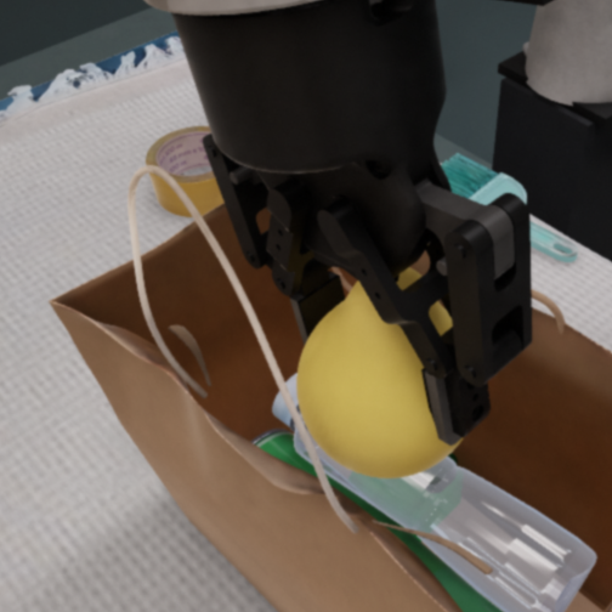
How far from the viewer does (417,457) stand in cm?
29.9

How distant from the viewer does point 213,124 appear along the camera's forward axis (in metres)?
0.242

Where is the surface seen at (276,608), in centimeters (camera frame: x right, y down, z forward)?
(-2.0, 20.7, 55.0)

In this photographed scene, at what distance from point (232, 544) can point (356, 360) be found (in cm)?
26.9

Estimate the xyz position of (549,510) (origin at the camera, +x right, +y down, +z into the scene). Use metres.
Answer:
(0.159, 0.134, 0.510)

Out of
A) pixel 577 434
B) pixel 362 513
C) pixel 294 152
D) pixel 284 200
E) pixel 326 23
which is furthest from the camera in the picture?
pixel 577 434

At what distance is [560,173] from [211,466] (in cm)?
73.1

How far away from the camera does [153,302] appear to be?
0.470 m

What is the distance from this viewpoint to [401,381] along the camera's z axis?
284mm

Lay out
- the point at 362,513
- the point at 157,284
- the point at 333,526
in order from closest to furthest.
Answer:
the point at 362,513 < the point at 333,526 < the point at 157,284

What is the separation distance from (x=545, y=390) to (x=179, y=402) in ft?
0.634

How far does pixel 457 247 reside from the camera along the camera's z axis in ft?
0.721

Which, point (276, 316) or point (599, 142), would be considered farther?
point (599, 142)

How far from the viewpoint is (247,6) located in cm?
19.7

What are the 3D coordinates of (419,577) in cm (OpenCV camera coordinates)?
(4.3, 10.3, 30.0)

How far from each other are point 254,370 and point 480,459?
172 mm

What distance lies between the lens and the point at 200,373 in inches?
21.55

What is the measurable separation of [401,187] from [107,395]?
0.300m

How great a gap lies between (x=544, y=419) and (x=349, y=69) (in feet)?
0.965

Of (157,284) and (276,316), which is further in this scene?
(276,316)

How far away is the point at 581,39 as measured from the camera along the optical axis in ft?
2.943

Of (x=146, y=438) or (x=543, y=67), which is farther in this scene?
(x=543, y=67)

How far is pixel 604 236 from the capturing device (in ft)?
3.694
